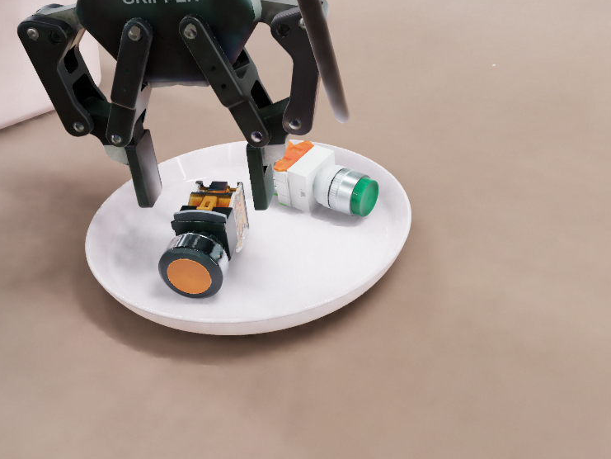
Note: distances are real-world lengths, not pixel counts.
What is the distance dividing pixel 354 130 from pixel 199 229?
0.200 metres

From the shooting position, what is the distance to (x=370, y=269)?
36.4 centimetres

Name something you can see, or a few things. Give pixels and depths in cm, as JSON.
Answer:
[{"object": "green push-button switch", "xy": [303, 185], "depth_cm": 40.4}, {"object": "black orange switch", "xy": [204, 230], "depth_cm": 35.8}]

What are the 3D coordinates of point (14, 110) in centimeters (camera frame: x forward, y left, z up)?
(54.9, 23.9, 9.8)

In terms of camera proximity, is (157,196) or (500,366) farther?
(157,196)

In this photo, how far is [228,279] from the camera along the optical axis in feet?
1.210

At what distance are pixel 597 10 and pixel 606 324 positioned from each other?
497 mm

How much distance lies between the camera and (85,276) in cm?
38.5

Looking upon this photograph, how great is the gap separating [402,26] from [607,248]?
40.5 centimetres

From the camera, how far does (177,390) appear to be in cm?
30.9

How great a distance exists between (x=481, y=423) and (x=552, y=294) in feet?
0.316

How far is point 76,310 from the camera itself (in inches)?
14.20

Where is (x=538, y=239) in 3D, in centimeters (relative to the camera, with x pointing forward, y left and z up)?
(38.6, -13.5, -0.6)

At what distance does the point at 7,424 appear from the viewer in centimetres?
30.0

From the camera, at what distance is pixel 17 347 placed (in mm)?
340

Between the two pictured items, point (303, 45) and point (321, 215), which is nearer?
point (303, 45)

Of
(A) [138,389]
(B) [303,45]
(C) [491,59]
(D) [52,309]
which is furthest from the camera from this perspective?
(C) [491,59]

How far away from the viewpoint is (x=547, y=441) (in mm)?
274
